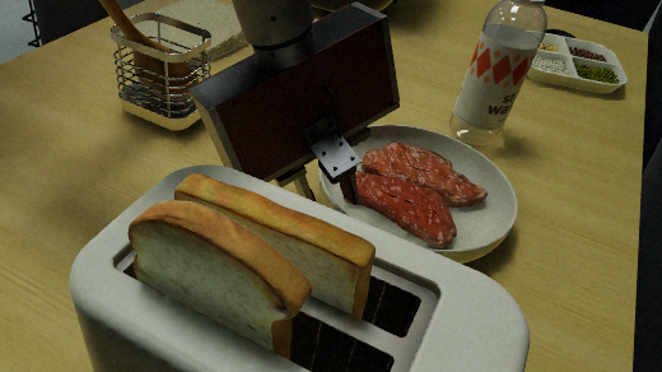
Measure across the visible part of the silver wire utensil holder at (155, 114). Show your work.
Physical span ~ 13.4 cm
Edges: (161, 14), (161, 126)
Apparent span = 126 - 14 = 112 px
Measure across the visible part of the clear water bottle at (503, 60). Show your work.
Physical span ~ 6.6 cm
Edges: (475, 48), (528, 72)
Apparent span = sqrt((528 - 475)**2 + (72 - 48)**2) = 58 px
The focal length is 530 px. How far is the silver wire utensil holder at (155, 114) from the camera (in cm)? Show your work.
Depth = focal length * physical span / apparent span = 530 * 13.4 / 112 = 63.4 cm
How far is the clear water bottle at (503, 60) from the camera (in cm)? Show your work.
Depth = focal length * physical span / apparent span = 530 * 6.6 / 58 = 60.3 cm
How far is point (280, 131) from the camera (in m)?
0.406
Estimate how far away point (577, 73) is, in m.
0.835
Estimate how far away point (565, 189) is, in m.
0.632
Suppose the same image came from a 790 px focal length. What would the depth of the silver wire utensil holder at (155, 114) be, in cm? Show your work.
Depth = focal length * physical span / apparent span = 790 * 13.4 / 112 = 94.5 cm
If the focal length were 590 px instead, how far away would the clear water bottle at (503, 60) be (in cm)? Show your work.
Depth = focal length * physical span / apparent span = 590 * 6.6 / 58 = 67.1 cm
